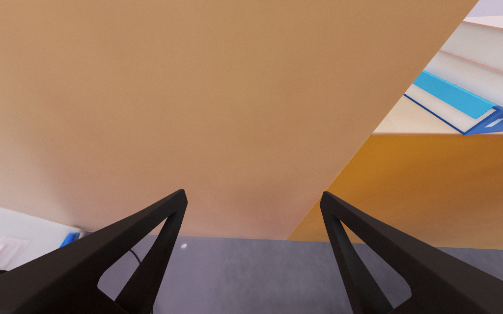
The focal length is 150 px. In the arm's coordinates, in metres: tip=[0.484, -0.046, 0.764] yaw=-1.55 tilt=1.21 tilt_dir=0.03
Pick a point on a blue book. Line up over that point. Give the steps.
Blue book: pixel (429, 94)
Spot straight below the gripper: (255, 266)
Gap right in the picture ≈ 0.290 m
Gap up in the picture ≈ 0.196 m
Picture right, in the arm's axes = (cos(yaw), sin(yaw)) = (cos(-1.55), sin(-1.55)) = (0.021, -1.000)
Picture up, in the arm's axes = (-sin(yaw), cos(yaw)) = (1.000, 0.021)
Move = gap right × picture right + gap up × picture up = 0.290 × (0.021, -1.000) + 0.196 × (1.000, 0.021) = (0.202, -0.286) m
New position = tip + move = (0.484, -0.046) + (0.202, -0.286) = (0.686, -0.332) m
Length of the move = √(0.202² + (-0.286)²) = 0.350 m
Lined up before the move (within 0.02 m)? 0.350 ≥ 0.02, so no
